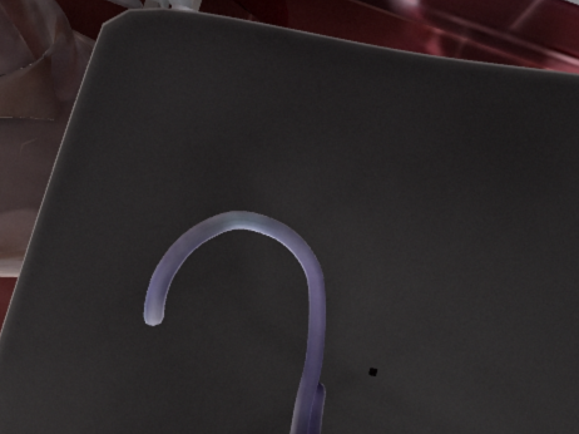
### Estimate the distance between the camera and pixel x=404, y=225. Give it in mm. Number only.
172

### Pixel x=504, y=286 is less than 100 millimetres from camera, true? Return a boolean.
False

### depth from camera for pixel x=265, y=211
Give it in mm. Number only.
177

### How much distance separates the camera from pixel x=407, y=182, in mm? Number only.
175

### What's the camera's distance to pixel x=292, y=285, in mm? Number only.
173

### What's the range from the camera to pixel x=206, y=77, in mm? Number only.
187

